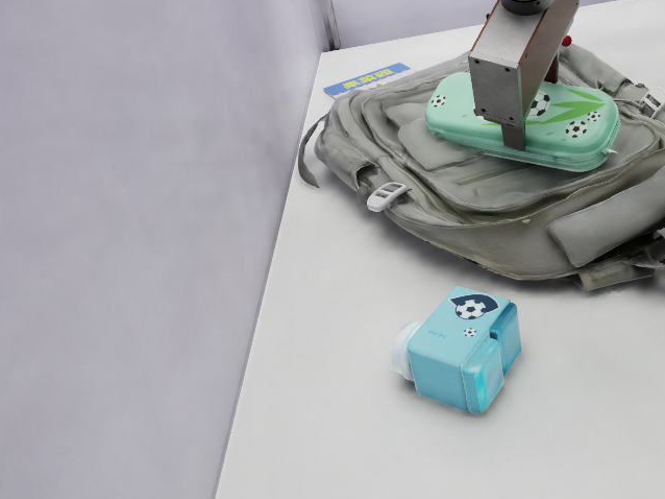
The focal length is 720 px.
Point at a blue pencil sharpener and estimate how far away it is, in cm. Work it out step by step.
Pixel: (452, 341)
Edges: (429, 398), (485, 293)
Size in pixels = √((485 - 429)² + (398 - 293)²) = 119 px
Real size ≈ 8.9 cm
Distance = focal length · real size / size in pixels = 720 · 8.9 / 119 = 53.8 cm
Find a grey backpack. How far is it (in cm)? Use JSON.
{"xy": [556, 226], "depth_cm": 59.3}
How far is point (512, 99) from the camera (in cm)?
61.0
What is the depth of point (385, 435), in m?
0.51
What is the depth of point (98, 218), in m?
0.39
